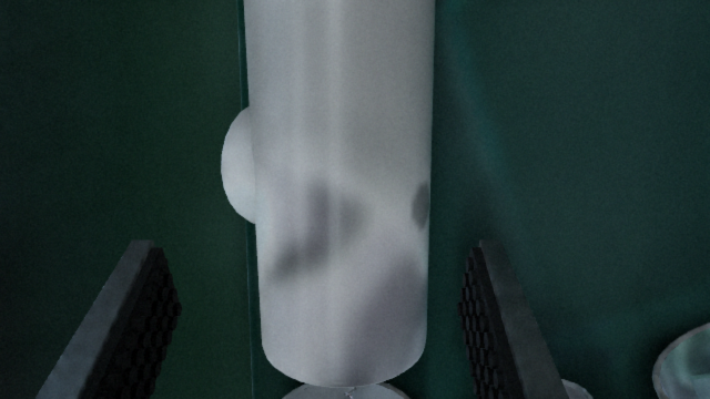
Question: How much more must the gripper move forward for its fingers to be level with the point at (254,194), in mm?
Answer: 14 millimetres

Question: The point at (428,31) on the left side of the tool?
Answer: Nope

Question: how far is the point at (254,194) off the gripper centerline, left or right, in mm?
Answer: 16 millimetres to the left

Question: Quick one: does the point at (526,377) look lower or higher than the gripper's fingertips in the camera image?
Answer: Lower

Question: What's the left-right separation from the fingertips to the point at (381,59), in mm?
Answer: 14 millimetres to the right

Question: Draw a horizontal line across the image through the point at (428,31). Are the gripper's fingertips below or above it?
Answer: Below

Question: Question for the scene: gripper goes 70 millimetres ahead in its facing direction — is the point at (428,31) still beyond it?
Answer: Nope

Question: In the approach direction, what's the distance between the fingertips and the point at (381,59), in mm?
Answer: 15 millimetres

